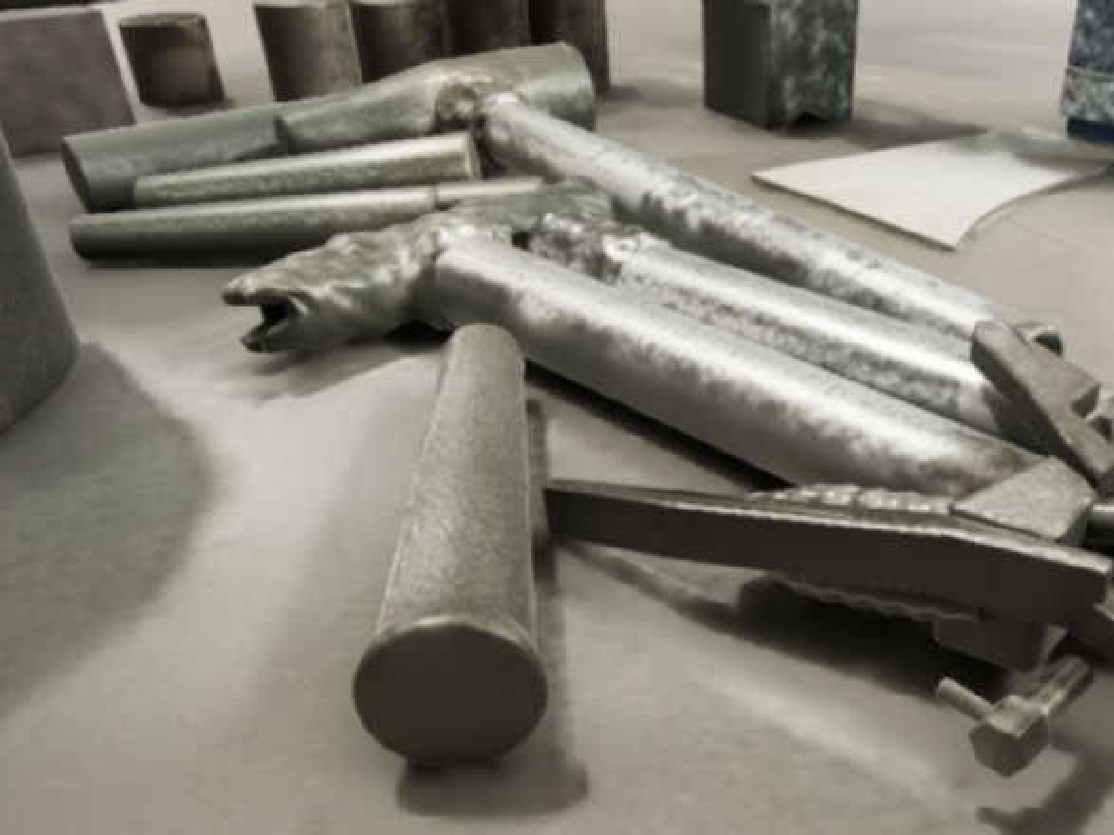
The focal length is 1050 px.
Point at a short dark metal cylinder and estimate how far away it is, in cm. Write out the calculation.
Position in the image: (173, 55)
Endpoints: (159, 13), (183, 106)
Size in pixels = sqrt((183 - 159)^2 + (106 - 13)^2) = 96 px
True size: about 5.2 cm
Depth = focal length * true size / size in pixels = 1050 * 5.2 / 96 = 56.9 cm
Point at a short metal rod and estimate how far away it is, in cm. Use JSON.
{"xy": [462, 543], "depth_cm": 16.9}
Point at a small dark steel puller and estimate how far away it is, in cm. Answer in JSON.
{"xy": [968, 572], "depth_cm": 16.2}
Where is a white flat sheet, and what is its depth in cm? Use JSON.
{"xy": [968, 177], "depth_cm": 42.1}
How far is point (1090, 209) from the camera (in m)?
0.395
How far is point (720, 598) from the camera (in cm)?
19.9
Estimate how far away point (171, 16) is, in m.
0.557
